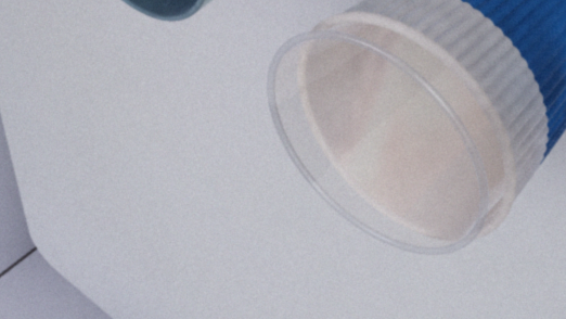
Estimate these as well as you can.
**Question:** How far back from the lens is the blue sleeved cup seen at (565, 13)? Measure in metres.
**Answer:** about 0.295 m

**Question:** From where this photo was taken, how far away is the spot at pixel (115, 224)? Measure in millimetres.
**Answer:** about 738 mm

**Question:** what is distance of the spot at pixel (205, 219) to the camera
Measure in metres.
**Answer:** about 0.635 m

